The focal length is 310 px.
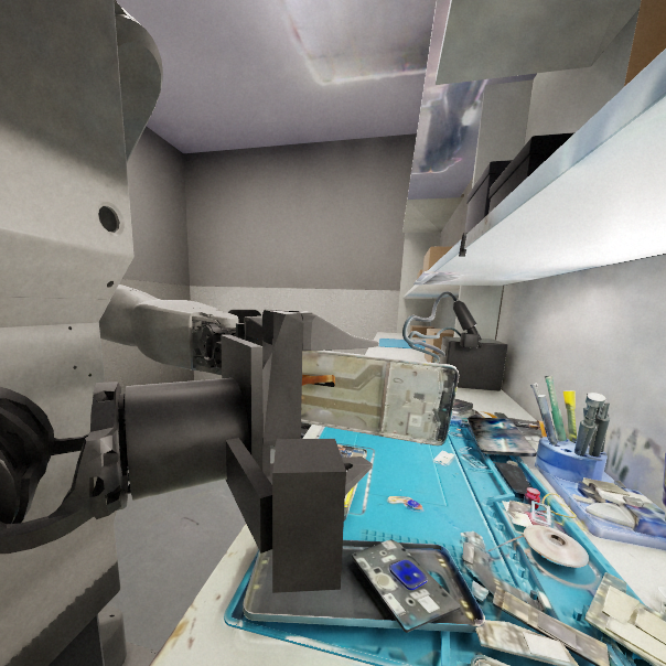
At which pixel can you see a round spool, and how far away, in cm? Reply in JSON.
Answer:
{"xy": [545, 538], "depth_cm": 27.1}

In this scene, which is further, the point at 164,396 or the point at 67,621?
the point at 67,621

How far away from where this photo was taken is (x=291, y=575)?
88 millimetres

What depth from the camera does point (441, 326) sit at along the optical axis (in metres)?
2.110

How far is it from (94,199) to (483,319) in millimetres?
964

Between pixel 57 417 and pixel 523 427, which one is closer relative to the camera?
pixel 57 417

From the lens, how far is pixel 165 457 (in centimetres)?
12.9

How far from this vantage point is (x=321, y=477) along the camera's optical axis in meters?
0.087

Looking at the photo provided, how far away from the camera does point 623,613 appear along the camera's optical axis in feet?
0.673

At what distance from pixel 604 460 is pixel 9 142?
2.236 feet

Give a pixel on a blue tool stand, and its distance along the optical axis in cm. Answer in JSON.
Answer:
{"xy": [556, 463], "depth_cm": 40.4}

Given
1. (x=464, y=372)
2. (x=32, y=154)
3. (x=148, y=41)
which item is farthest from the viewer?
(x=464, y=372)

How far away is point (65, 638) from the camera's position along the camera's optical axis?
1.004 feet

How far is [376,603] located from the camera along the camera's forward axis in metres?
0.207

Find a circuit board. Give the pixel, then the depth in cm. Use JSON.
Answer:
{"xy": [624, 629], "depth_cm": 19.4}

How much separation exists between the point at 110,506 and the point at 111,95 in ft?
1.303

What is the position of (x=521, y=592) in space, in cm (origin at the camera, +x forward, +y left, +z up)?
(23.0, -15.0, -21.3)

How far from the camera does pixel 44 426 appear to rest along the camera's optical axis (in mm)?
140

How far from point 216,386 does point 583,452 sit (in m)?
0.466

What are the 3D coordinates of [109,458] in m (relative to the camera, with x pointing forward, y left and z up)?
(0.115, 0.091, -0.053)
